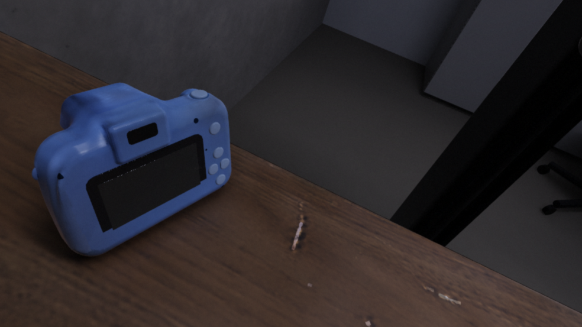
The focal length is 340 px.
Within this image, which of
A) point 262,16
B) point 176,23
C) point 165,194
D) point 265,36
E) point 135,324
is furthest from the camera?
point 265,36

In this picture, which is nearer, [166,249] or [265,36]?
[166,249]

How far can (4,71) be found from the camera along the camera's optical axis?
214 mm

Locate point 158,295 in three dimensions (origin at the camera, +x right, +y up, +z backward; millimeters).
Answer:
(-56, -56, -146)

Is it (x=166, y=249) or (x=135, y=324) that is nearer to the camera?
(x=135, y=324)

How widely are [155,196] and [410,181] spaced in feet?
5.25

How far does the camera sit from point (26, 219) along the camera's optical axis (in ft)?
0.51

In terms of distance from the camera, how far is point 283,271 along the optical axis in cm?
16.9

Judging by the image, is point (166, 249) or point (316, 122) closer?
point (166, 249)

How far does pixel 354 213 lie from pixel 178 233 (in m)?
0.10

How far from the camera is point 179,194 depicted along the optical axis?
163 mm

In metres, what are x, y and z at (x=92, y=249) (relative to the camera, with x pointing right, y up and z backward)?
(-0.081, -0.035, -0.140)

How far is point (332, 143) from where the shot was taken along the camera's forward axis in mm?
1669

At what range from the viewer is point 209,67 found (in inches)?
48.91

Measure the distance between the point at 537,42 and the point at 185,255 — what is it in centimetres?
64.9

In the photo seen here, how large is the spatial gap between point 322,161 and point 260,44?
2.050 feet

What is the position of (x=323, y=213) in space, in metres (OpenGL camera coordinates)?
(0.019, -0.029, -0.201)

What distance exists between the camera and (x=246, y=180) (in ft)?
0.67

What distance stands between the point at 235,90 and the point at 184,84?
475 millimetres

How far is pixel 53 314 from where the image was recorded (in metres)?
0.13

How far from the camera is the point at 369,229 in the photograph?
0.20m

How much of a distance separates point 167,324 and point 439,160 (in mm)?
734

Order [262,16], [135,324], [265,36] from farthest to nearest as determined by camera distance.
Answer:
[265,36] > [262,16] > [135,324]
